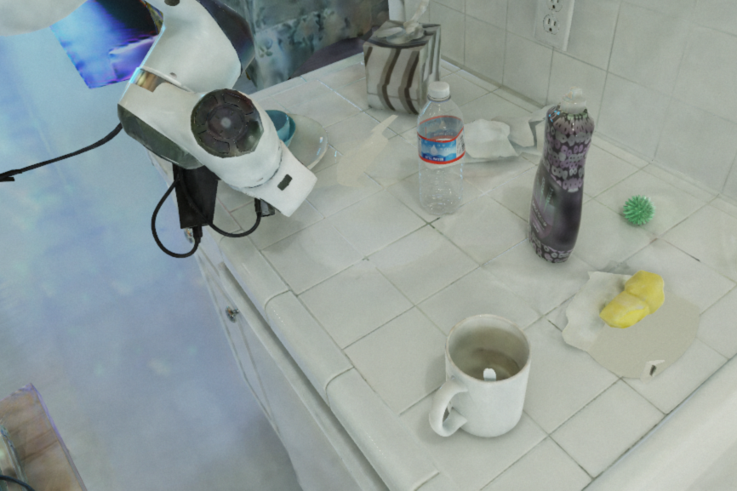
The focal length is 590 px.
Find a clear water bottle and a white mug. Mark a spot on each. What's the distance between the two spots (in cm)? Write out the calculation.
Clear water bottle: at (444, 147), depth ≈ 79.0 cm
White mug: at (503, 345), depth ≈ 61.7 cm
Difference in the image plane ≈ 23.2 cm
Depth difference = 79.0 − 61.7 = 17.3 cm
Straight-line distance = √(difference in the image plane² + depth difference²) = √(23.2² + 17.3²) = 28.9 cm
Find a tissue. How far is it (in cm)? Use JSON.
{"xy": [414, 31], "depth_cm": 104.4}
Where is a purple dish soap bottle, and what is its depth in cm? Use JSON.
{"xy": [564, 154], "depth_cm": 67.3}
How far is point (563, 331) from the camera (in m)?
0.68
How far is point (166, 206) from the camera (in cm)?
246.4
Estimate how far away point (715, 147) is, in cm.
83.0
